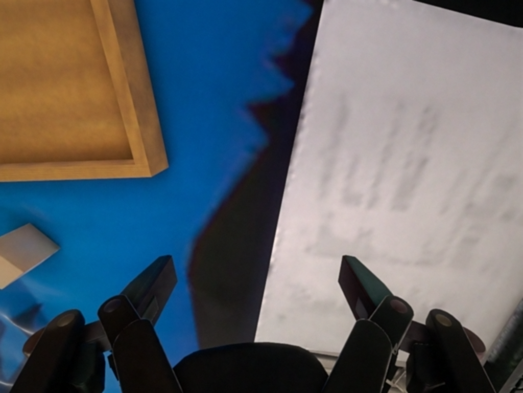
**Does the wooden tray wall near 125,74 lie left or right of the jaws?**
For the wooden tray wall near 125,74, it's left.

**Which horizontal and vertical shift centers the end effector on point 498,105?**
15.5 centimetres to the right and 8.8 centimetres up to line up with point 498,105.

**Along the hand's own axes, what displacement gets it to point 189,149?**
Move the gripper 4.9 centimetres to the left, 6.0 centimetres up and 3.4 centimetres forward.

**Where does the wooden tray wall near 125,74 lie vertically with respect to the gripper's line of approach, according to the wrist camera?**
10.2 centimetres up.

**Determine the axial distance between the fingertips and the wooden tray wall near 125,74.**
0.9 centimetres forward.

